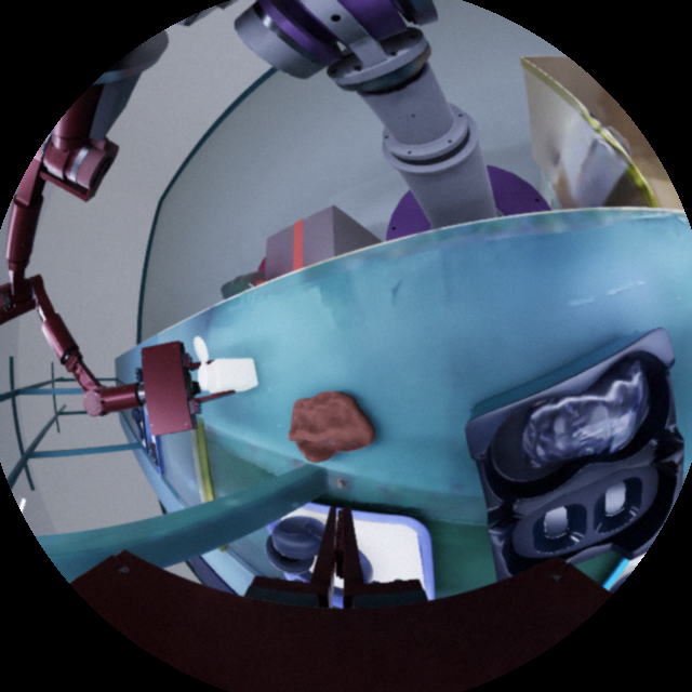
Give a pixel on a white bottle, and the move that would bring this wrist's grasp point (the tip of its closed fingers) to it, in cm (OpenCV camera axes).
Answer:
(215,377), offset (-21.2, -5.5, 24.8)

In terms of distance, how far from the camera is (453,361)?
25.3 cm

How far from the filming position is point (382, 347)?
302 millimetres

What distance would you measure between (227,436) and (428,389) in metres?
0.471

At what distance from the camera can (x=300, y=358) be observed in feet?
1.244

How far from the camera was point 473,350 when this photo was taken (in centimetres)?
24.1

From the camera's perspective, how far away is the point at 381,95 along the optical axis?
0.592 feet

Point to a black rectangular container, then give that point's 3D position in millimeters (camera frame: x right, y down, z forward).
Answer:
[549,536], at (207, 193, 140)

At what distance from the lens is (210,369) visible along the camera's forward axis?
37.4cm

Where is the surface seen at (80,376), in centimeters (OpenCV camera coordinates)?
(-55.2, 6.4, 30.9)

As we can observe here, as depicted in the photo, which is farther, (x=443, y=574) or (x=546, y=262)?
(x=443, y=574)

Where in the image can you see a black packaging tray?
[497, 439]

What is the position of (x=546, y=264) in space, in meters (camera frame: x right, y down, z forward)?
(0.207, -0.084, 0.192)

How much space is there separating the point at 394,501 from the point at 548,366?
0.815 ft

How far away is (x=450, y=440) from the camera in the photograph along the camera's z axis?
0.250m

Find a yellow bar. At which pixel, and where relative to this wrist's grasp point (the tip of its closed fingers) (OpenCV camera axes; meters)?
(201, 467), offset (-0.401, 0.232, 0.438)

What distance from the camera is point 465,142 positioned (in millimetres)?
242

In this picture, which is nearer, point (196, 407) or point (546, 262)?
point (546, 262)

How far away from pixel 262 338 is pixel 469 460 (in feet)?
1.235

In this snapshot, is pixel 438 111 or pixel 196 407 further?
pixel 196 407

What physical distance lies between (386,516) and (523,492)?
162 mm
